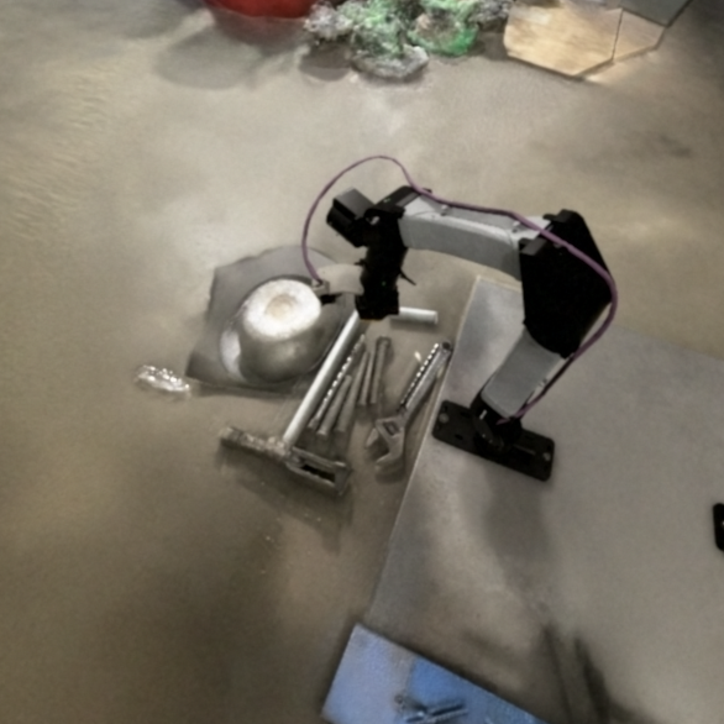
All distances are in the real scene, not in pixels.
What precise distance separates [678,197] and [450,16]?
1.008m

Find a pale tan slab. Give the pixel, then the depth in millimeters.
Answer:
(546, 27), 1606 millimeters

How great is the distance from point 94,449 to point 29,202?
620mm

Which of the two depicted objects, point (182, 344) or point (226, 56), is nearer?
point (182, 344)

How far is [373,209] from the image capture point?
579 millimetres

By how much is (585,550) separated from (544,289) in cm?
48.0

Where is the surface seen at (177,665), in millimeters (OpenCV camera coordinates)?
(-206, 336, 704)

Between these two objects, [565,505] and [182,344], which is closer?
[565,505]

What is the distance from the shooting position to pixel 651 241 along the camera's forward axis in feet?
3.494

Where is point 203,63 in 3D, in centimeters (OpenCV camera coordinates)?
(-48.6, -94.2, 139.1)

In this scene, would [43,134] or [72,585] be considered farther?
[43,134]

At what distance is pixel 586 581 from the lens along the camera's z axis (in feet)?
2.409

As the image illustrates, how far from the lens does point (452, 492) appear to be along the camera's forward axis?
0.790m

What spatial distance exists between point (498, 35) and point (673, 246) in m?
1.164

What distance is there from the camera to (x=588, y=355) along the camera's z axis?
0.909m

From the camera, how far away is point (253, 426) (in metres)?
0.842

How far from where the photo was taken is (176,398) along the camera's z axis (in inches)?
34.02

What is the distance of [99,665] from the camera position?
2.315ft
